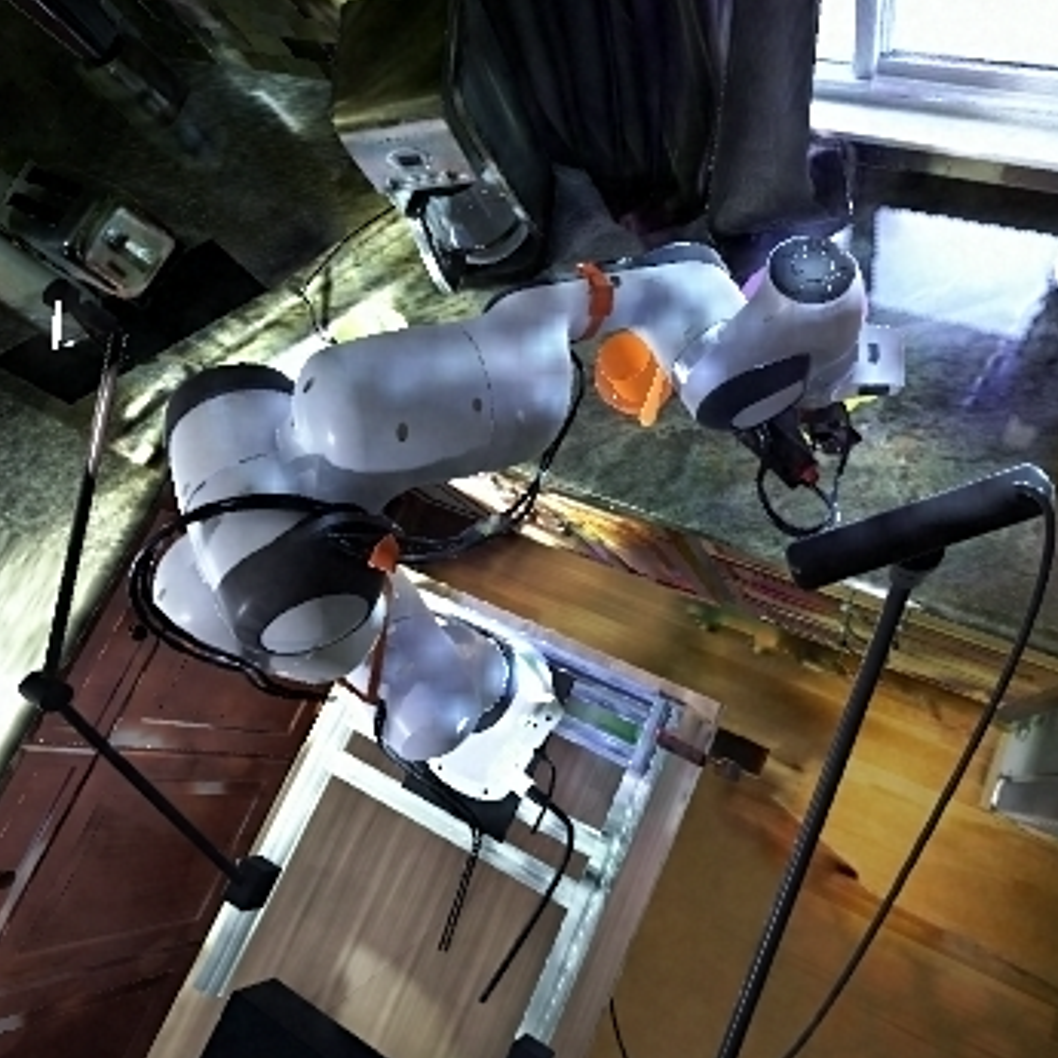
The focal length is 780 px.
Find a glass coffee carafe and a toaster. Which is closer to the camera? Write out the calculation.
Glass coffee carafe: pixel (464, 219), depth: about 116.9 cm
Toaster: pixel (124, 243), depth: about 139.3 cm
Depths: 116.9 < 139.3
Closer to the camera: glass coffee carafe
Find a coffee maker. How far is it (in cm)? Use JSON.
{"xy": [437, 130], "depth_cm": 99.2}
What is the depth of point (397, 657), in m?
0.778
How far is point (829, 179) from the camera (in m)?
1.153
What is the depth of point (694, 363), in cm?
66.3
